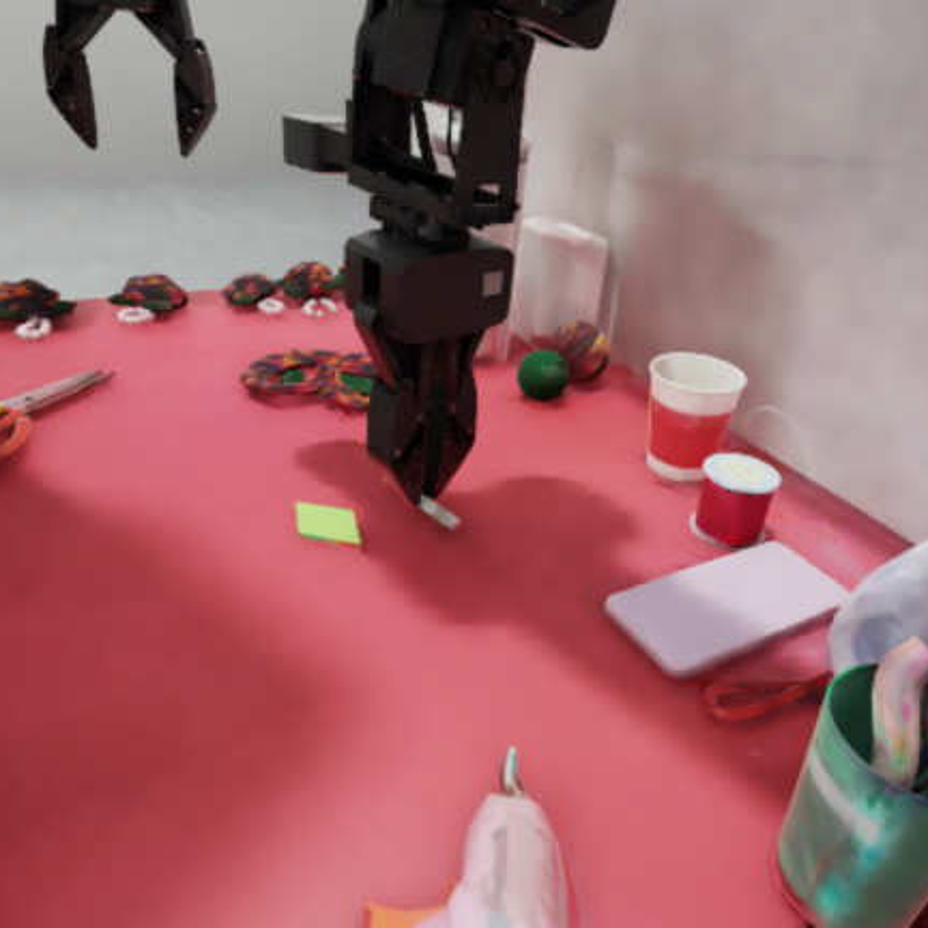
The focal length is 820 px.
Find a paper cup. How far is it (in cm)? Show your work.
Pixel: (699, 409)
Endpoints: (693, 482), (700, 354)
Apparent size = sqrt((700 - 693)^2 + (482 - 354)^2) = 128 px
Actual size ≈ 10.0 cm
Depth = focal length * actual size / apparent size = 820 * 10.0 / 128 = 64.1 cm
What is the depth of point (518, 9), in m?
0.388
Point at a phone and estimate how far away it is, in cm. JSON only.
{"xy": [778, 598], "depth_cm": 49.4}
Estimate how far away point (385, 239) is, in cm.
44.8
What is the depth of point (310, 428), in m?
0.633
